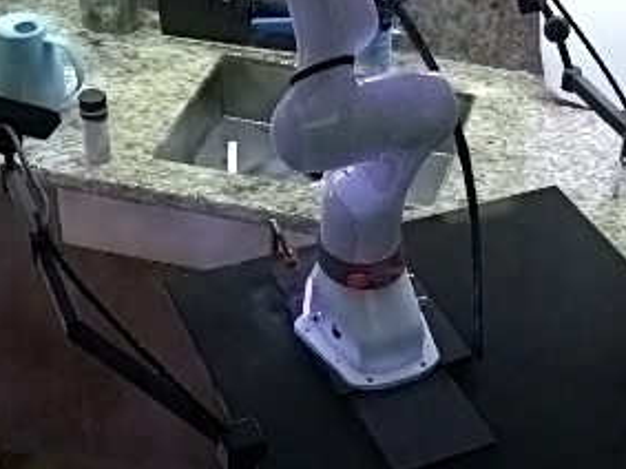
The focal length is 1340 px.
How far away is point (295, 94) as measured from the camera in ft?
5.556

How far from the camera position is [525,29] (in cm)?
262.2

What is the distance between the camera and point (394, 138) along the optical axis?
1.709 m

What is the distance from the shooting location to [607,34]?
250.4 centimetres

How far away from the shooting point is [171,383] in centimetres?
170.8

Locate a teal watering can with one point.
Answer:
[21, 67]

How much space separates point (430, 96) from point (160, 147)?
0.858 m

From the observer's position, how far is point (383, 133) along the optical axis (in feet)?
5.576

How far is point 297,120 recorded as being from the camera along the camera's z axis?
166.8cm

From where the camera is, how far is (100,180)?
7.752ft

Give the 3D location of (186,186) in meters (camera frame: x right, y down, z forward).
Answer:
(-0.216, -0.083, 2.349)

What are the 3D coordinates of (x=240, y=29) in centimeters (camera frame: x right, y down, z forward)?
(-14.6, -41.1, 270.0)
